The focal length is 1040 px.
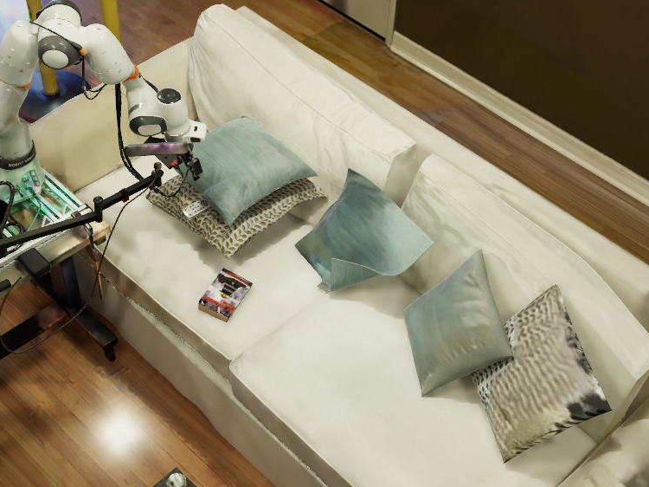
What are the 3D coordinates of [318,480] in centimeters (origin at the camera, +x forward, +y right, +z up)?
(319.9, -2.0, -72.3)

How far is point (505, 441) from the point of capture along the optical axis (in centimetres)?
304.4

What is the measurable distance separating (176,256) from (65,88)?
158.2 centimetres

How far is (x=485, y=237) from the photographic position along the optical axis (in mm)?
3238

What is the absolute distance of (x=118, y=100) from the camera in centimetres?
327.4

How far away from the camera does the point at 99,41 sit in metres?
2.881

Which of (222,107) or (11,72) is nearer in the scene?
(11,72)

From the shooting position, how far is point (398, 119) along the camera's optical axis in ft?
11.758

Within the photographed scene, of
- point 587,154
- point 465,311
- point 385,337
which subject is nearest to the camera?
point 465,311

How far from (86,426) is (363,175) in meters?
1.299

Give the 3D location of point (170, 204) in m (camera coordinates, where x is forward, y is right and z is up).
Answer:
(3.585, -0.529, 0.132)

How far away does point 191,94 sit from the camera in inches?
156.11

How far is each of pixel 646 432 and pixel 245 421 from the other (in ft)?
4.095

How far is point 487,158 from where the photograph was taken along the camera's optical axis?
4.626m

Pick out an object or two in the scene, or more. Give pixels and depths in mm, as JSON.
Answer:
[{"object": "rectangular box", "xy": [233, 287], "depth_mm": 3410}, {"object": "blue pillow", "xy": [463, 328], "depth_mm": 3131}, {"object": "patterned pillow", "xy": [551, 357], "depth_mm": 2990}]

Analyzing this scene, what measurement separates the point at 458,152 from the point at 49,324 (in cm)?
159.2

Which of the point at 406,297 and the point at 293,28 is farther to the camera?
the point at 293,28

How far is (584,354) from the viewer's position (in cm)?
297.0
